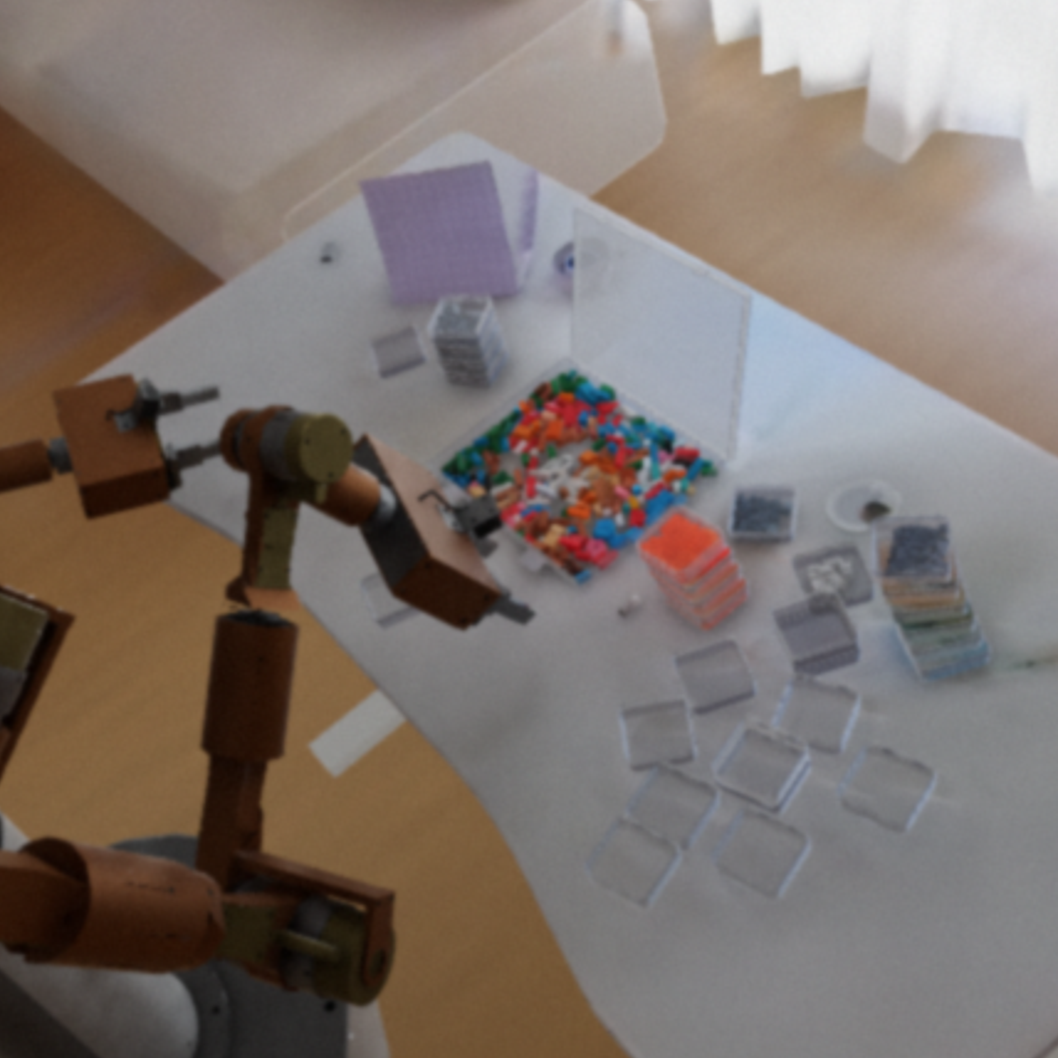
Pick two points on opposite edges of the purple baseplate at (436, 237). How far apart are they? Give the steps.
True size ~ 14.4 cm
Endpoints: (379, 249), (503, 224)
Apparent size = sqrt((503 - 379)**2 + (249 - 224)**2) = 126 px
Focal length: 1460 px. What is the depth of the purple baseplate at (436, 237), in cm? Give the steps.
Distance = focal length * true size / apparent size = 1460 * 14.4 / 126 = 166.9 cm
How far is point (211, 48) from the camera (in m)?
2.866
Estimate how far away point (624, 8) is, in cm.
262.9
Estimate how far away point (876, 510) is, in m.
1.248
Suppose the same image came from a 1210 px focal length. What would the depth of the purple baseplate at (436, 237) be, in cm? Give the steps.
Distance = focal length * true size / apparent size = 1210 * 14.4 / 126 = 138.3 cm
